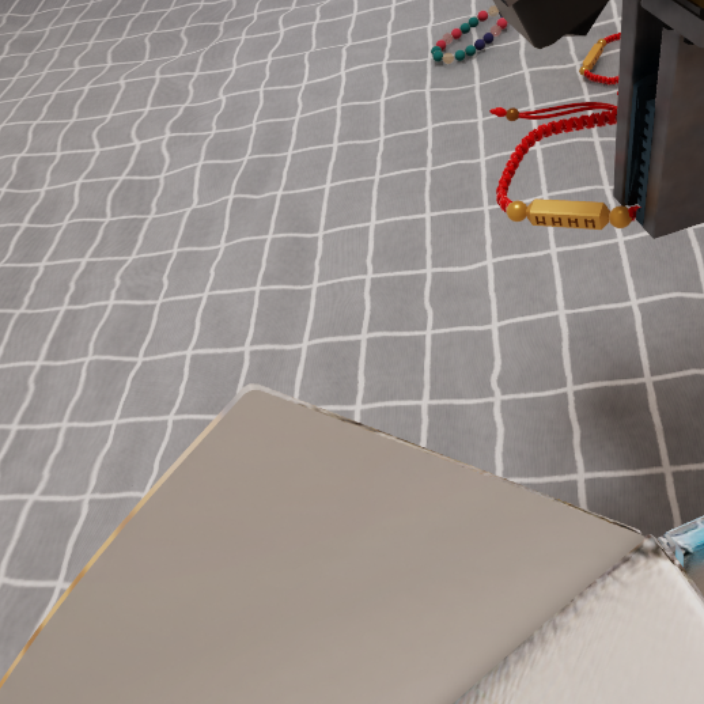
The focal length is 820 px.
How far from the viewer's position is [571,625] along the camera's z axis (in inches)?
8.90

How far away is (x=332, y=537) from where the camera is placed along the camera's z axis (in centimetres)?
17.9

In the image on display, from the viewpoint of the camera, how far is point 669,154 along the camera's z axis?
21.4 cm

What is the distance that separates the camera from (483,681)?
242 mm

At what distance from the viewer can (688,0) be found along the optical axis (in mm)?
170

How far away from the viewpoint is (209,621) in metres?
0.184

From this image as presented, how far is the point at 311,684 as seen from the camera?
0.213 m

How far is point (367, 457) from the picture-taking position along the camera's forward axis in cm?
16.8

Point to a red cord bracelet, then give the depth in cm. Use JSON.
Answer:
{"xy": [575, 216], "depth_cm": 24.8}
